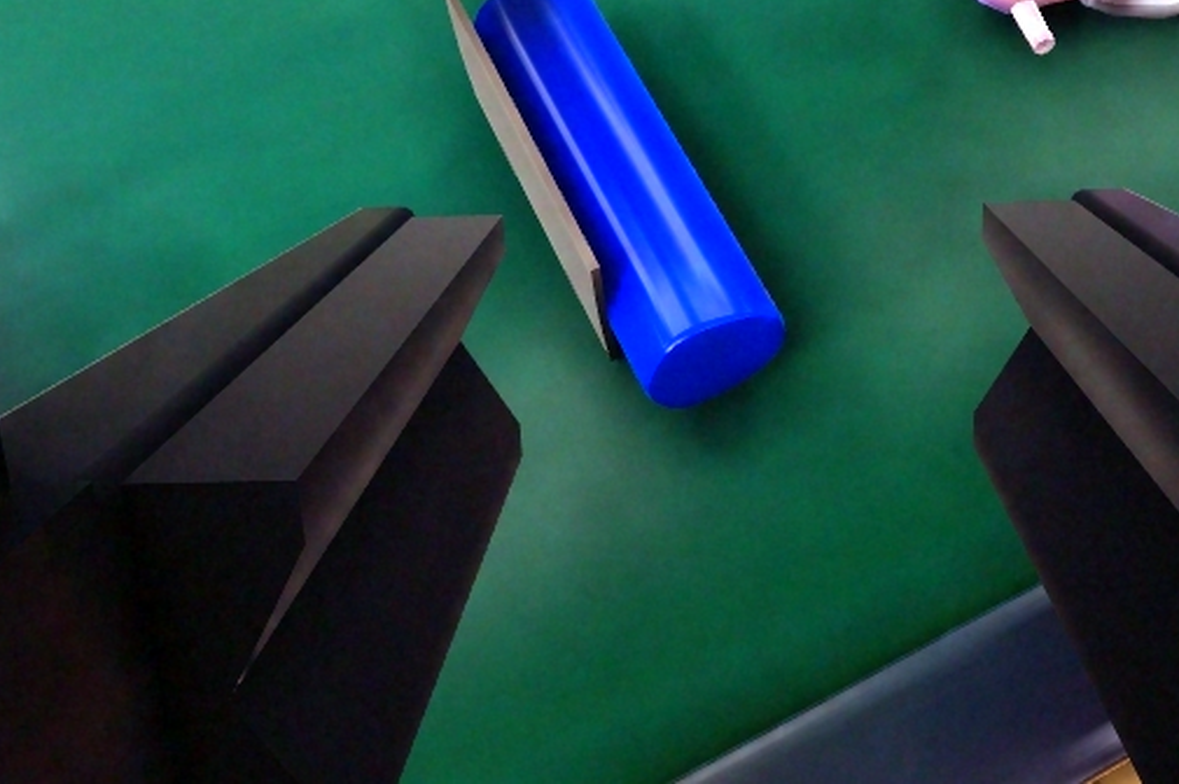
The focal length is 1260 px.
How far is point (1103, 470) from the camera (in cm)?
8.3
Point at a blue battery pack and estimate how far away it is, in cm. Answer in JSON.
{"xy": [524, 45], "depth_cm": 17.3}
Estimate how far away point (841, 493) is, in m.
0.163
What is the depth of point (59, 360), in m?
0.175
